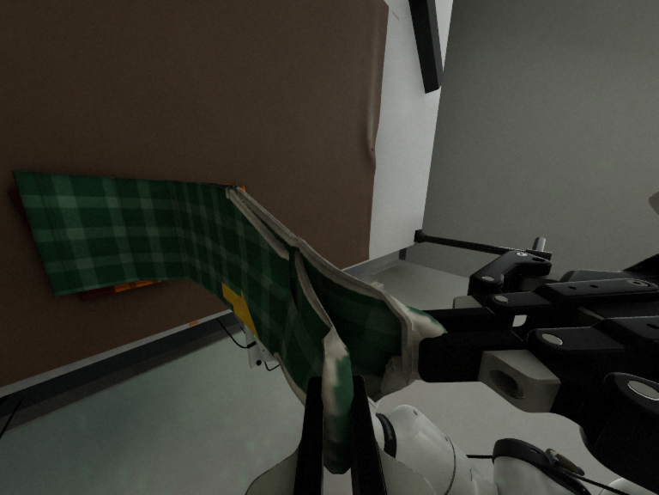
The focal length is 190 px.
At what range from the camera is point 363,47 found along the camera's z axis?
0.532 metres

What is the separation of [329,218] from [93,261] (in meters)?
0.460

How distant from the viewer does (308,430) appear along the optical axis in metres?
0.058

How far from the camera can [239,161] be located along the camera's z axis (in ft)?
1.259

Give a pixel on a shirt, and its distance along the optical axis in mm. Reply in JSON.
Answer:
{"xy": [86, 255], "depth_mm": 258}

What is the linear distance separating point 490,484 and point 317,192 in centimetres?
66.9

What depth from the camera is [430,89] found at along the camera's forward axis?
0.775 meters

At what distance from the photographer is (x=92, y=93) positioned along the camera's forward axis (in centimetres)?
25.2

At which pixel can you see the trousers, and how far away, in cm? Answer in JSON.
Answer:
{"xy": [102, 290], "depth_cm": 28.1}

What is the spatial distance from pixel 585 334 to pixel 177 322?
498mm

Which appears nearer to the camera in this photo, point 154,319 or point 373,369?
point 373,369

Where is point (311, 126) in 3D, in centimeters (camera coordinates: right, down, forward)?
(-4.5, -29.6, 47.4)

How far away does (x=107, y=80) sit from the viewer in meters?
0.258

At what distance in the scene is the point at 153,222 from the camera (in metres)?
0.280

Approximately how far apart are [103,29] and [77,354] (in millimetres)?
450

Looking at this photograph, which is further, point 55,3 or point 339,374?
point 55,3

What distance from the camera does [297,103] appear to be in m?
0.439

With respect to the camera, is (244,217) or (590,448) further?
(244,217)

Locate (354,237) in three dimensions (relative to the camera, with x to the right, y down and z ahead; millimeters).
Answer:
(89, -34, 675)
